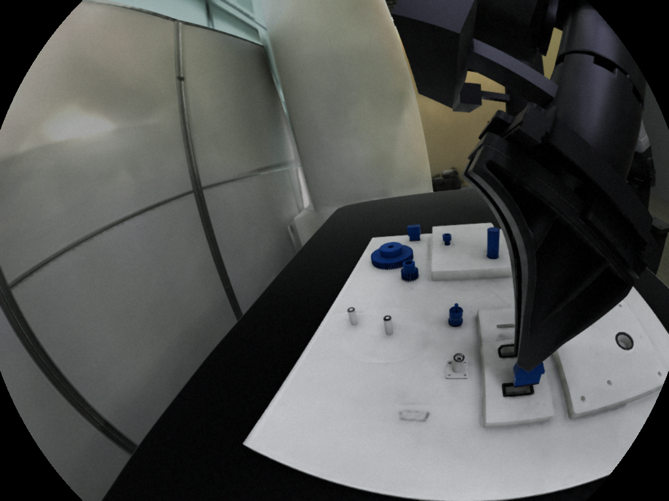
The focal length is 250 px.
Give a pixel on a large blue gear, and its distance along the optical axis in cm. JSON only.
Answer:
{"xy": [385, 258], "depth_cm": 33.8}

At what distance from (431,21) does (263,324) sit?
31.4 centimetres

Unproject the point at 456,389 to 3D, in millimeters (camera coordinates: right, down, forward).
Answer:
(88, 100, 142)

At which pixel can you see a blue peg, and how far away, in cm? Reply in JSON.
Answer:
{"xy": [494, 232], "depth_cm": 24.3}

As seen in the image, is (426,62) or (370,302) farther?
(370,302)

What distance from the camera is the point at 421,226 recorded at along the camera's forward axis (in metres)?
0.46

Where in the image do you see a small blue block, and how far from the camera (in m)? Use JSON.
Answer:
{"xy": [519, 378], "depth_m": 0.106}

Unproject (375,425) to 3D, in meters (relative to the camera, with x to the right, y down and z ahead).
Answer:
(0.028, 0.119, 0.135)

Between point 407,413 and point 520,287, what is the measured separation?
11.0cm

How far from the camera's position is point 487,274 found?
0.24 m

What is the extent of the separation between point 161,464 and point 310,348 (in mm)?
187

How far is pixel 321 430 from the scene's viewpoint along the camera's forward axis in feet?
0.46

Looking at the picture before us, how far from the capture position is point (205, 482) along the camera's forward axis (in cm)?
10.4

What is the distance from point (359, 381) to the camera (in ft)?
0.57

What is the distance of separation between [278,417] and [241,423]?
0.04 metres

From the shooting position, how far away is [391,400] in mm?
152

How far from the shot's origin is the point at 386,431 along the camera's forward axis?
12.9 cm

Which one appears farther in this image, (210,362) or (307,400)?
(210,362)

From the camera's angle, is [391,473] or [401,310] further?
[401,310]

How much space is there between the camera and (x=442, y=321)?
21.2 cm
